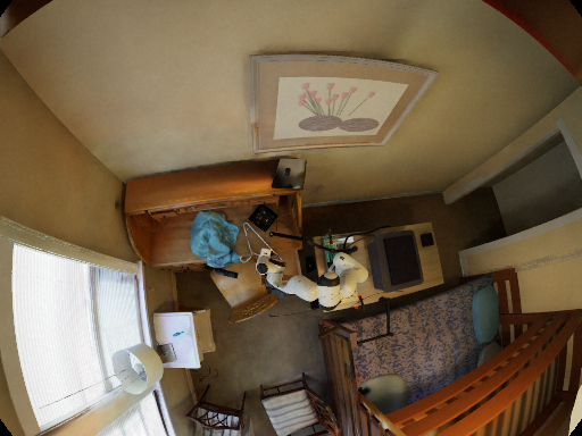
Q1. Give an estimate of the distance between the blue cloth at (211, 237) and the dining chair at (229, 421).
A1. 1.73 m

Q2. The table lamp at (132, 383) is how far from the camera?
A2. 1.08 m

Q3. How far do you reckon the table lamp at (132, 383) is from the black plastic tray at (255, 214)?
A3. 1.56 m

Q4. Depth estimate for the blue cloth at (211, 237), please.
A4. 1.78 m

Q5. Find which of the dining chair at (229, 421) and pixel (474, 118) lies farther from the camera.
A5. the dining chair at (229, 421)

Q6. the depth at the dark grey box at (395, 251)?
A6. 1.71 m

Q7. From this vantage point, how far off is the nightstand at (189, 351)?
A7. 1.62 m

